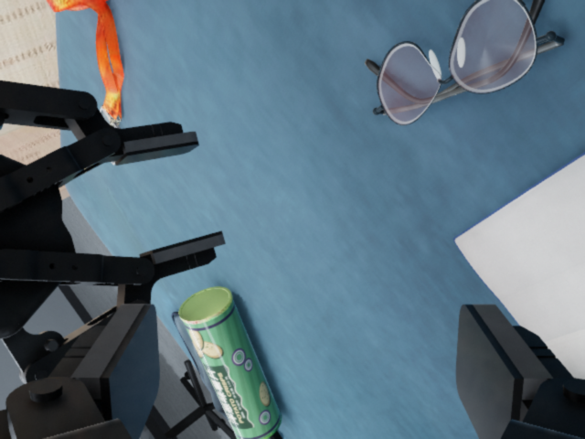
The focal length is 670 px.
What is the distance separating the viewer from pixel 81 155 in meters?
0.297

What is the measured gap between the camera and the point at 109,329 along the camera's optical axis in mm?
133

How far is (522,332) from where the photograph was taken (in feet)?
0.463

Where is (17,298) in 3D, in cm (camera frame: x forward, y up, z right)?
(27.8, -3.3, -11.3)

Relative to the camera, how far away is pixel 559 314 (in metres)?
0.400

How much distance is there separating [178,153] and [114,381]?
0.753ft

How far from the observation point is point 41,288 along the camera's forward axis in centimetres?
28.3

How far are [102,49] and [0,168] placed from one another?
45.1cm

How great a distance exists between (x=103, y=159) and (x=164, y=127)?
1.27 inches

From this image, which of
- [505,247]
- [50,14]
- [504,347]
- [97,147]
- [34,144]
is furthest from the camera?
[34,144]

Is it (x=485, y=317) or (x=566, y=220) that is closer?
(x=485, y=317)

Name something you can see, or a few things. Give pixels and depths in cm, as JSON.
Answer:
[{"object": "glasses", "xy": [485, 47], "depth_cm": 33.1}, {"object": "orange lanyard", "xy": [104, 18], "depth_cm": 66.3}, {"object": "green can", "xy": [252, 393], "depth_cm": 82.7}]

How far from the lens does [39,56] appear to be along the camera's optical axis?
3.563 feet

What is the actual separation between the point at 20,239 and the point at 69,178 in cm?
3.6

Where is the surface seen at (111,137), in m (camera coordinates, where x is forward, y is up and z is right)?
(0.303, 0.037, -0.082)

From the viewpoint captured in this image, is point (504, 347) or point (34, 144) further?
point (34, 144)

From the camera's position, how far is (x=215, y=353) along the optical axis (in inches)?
31.17

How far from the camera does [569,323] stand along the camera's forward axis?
0.398m
